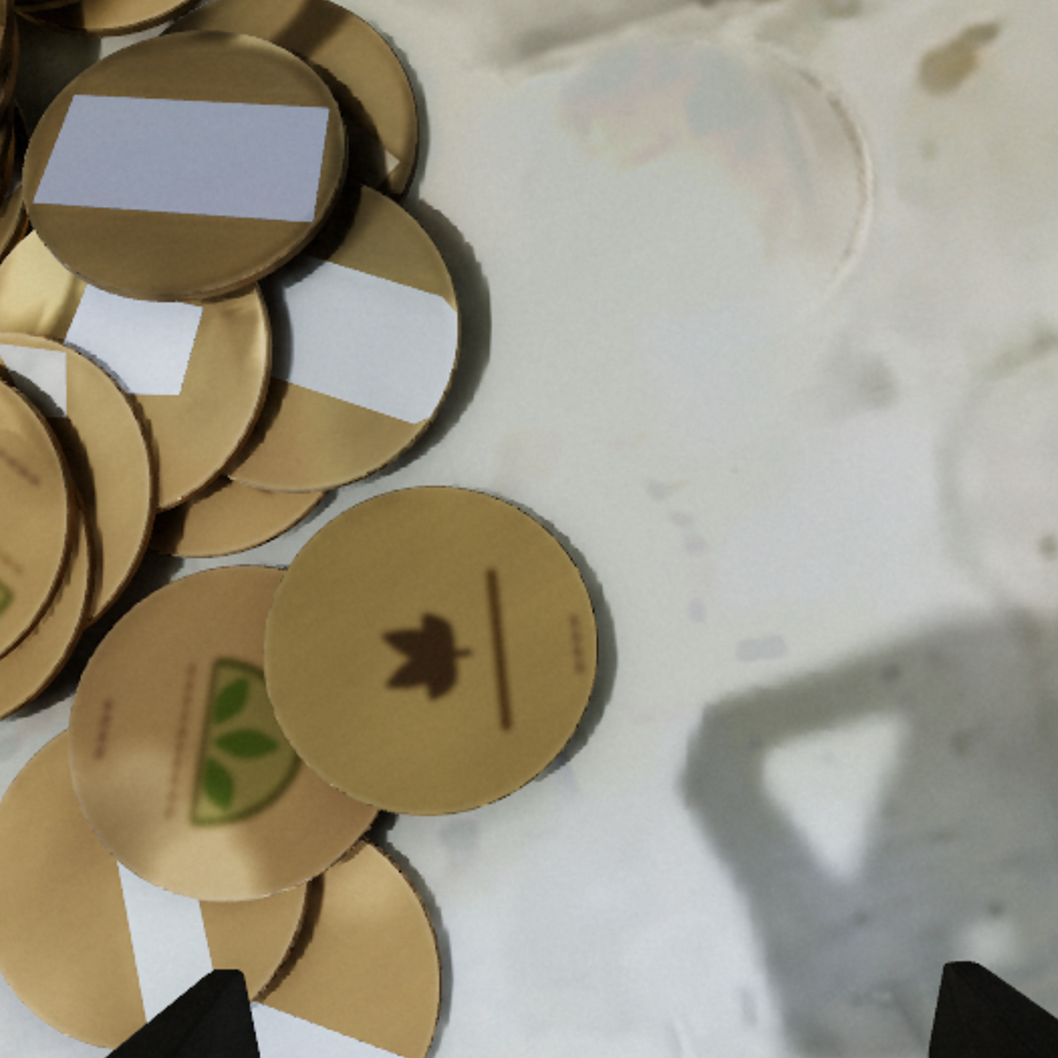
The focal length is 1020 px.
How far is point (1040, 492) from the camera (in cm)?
17.5
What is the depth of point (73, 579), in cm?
16.8
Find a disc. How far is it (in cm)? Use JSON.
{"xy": [248, 144], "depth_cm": 17.5}
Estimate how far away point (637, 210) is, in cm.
18.2
